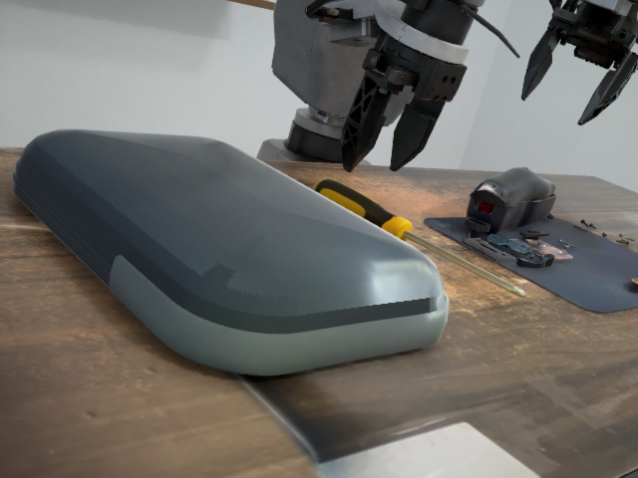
The black housing at pixel [493, 221] is at a depth of 640 millimeters.
The blue bracket plate at pixel [518, 248] is at a depth of 621 millimeters.
Point [183, 159] is at a depth of 469 millimeters.
The dark grey case at pixel [213, 290] is at a depth of 330 millimeters.
Point [407, 117] is at a depth of 594 millimeters.
The grey cutter blade at pixel [490, 249] is at a depth of 615 millimeters.
Between point [177, 330] and point [420, 104], the more distant from the lens is point [420, 104].
